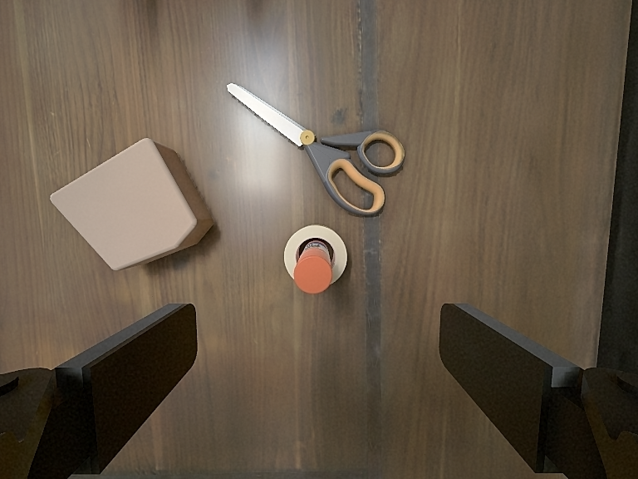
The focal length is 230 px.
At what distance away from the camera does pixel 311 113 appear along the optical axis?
0.813 ft

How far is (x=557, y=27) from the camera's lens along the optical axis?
0.238 meters

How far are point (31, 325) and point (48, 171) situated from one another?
0.179 meters

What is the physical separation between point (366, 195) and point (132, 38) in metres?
0.292

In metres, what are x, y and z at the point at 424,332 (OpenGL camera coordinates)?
(0.121, -0.106, -0.269)

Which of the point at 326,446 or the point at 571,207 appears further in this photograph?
the point at 326,446

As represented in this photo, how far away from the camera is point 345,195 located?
0.255 meters

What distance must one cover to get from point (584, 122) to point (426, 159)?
0.168m

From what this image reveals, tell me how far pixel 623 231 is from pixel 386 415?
1.307ft

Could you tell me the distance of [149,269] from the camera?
10.43 inches

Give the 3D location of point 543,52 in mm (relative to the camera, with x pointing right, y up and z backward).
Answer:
(231, 191, -240)

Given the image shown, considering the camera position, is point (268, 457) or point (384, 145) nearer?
point (384, 145)

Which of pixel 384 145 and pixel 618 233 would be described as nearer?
pixel 384 145

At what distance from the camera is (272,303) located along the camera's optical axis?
26.7cm

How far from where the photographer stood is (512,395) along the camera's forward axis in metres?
0.051

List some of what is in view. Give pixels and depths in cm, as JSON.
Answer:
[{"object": "white tape roll", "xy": [309, 232], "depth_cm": 23.2}, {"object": "light pink beige block", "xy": [146, 184], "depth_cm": 21.7}]

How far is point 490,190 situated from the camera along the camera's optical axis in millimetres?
254

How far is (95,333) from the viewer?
0.894 ft
